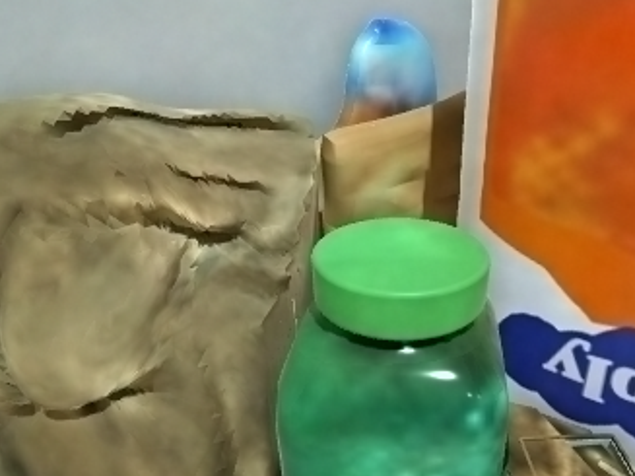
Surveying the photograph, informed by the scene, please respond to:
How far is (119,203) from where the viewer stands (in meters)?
0.207

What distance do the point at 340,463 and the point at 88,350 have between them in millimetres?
108

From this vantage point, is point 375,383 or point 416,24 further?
point 416,24

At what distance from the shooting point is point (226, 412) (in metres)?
0.246

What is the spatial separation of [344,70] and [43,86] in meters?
0.172

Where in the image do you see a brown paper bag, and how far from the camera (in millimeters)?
(183, 271), 217 millimeters

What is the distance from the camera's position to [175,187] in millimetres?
209

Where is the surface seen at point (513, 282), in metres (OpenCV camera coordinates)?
(0.095, 0.023, 0.227)

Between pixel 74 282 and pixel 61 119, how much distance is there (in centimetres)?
6.2

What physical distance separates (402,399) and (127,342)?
118 millimetres

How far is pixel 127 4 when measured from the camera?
0.901 ft

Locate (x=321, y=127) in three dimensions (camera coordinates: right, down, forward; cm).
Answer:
(0.8, -7.0, 35.3)

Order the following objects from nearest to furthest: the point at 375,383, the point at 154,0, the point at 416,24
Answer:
the point at 375,383, the point at 154,0, the point at 416,24

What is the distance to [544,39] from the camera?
0.618ft

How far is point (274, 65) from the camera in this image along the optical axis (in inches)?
12.70

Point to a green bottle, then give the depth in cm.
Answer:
[350,430], 14.6 cm

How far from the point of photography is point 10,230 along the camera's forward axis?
0.666ft

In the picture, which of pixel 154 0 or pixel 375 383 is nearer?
pixel 375 383

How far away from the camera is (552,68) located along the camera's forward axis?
0.620ft
